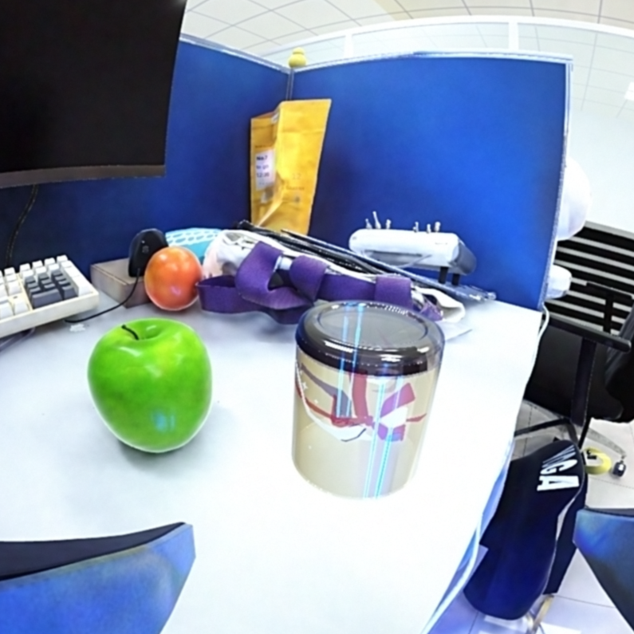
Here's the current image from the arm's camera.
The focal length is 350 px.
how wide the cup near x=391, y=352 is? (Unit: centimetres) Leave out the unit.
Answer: 7
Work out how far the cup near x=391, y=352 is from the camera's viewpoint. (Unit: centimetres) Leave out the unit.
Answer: 14
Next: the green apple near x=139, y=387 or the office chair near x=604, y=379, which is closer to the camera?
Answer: green apple
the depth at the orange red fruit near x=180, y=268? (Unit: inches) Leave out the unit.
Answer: 15
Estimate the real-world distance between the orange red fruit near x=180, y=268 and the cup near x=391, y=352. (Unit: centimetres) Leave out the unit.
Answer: 31
